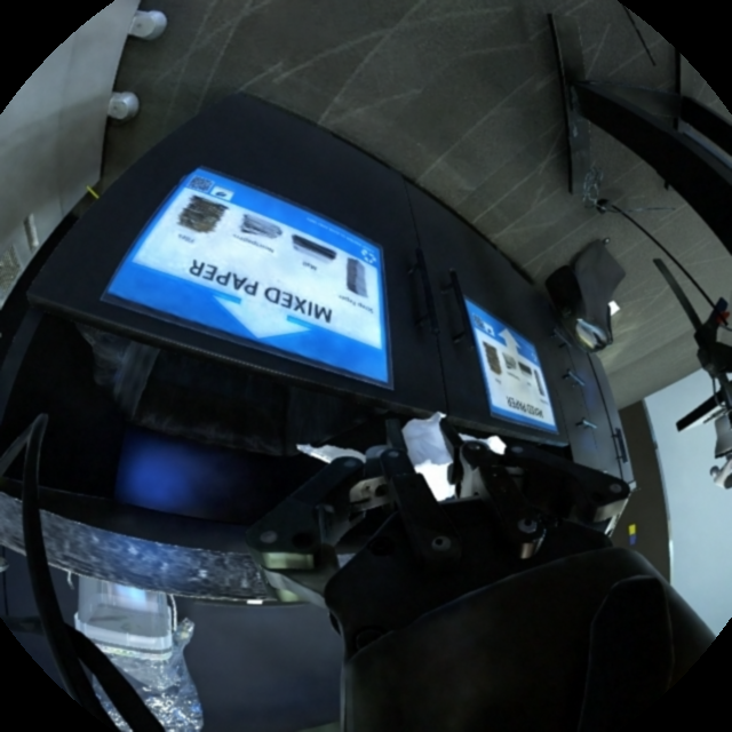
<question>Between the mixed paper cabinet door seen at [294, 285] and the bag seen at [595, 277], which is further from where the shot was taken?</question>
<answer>The bag.</answer>
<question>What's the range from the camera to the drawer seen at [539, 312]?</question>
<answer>~86.3cm.</answer>
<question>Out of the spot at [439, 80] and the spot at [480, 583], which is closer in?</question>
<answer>The spot at [480, 583].</answer>
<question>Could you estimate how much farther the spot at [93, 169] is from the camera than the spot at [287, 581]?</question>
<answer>~39.9cm.</answer>
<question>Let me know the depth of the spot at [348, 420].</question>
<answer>~45.3cm.</answer>
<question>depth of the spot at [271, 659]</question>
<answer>~52.5cm.</answer>
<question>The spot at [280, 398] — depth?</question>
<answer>~67.6cm.</answer>
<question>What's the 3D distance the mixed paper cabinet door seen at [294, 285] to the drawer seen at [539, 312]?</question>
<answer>~84.9cm.</answer>
